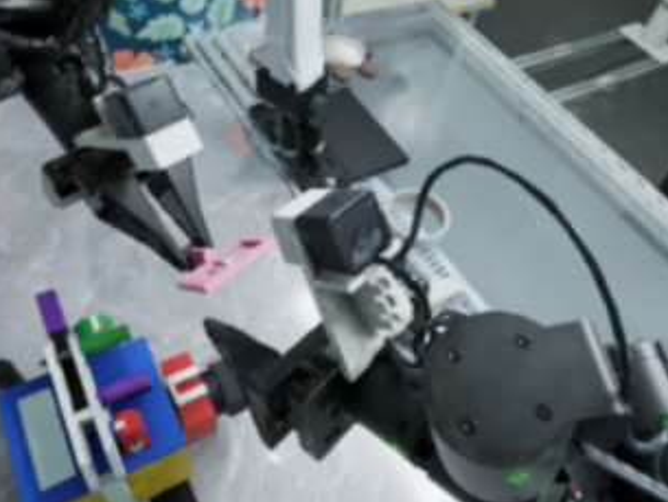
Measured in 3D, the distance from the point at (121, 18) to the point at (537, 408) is 91.5 centimetres.
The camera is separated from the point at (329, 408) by 29.3 centimetres.
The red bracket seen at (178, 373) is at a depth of 50.0 centimetres.
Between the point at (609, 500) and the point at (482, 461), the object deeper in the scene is the point at (609, 500).
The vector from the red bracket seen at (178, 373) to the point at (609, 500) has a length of 36.7 centimetres.
